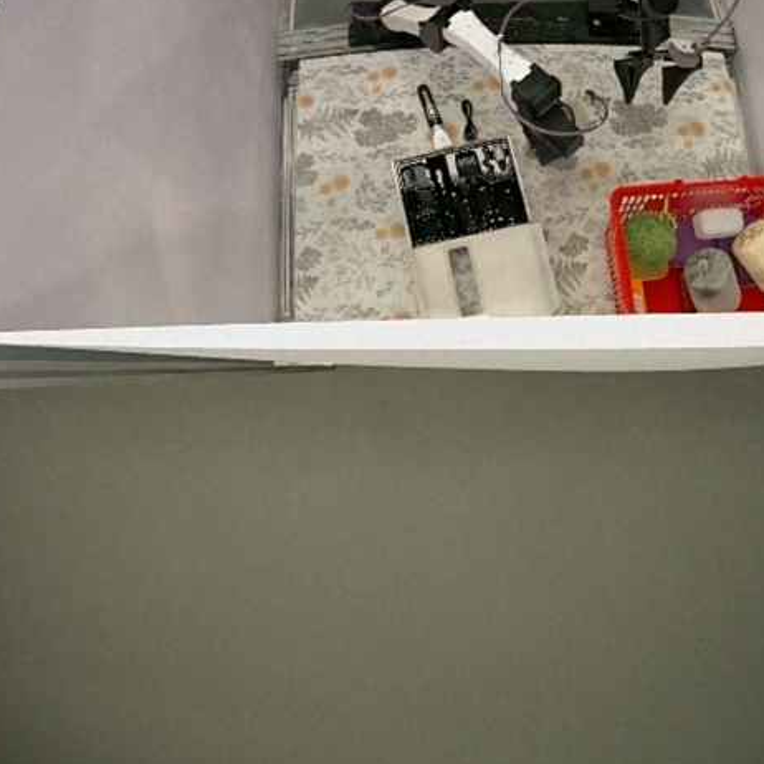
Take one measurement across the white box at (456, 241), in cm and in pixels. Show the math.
Actual size: about 28.7 cm
Opposite edges: (407, 252), (540, 224)
Apparent size = sqrt((540 - 407)^2 + (252 - 224)^2) = 136 px
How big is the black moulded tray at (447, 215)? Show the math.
Actual size: about 25.6 cm
Opposite edges: (403, 205), (517, 180)
Apparent size = sqrt((517 - 403)^2 + (205 - 180)^2) = 117 px
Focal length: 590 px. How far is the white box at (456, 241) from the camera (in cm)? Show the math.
Depth = focal length * actual size / apparent size = 590 * 28.7 / 136 = 124.5 cm
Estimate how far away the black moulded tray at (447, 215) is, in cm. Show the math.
Depth = focal length * actual size / apparent size = 590 * 25.6 / 117 = 129.1 cm
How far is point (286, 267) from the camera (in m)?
1.363
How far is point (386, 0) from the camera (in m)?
1.195
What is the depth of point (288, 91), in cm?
138.8
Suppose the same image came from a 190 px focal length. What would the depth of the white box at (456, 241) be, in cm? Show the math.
Depth = focal length * actual size / apparent size = 190 * 28.7 / 136 = 40.1 cm
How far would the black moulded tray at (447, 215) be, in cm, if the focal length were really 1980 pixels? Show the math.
Depth = focal length * actual size / apparent size = 1980 * 25.6 / 117 = 433.2 cm
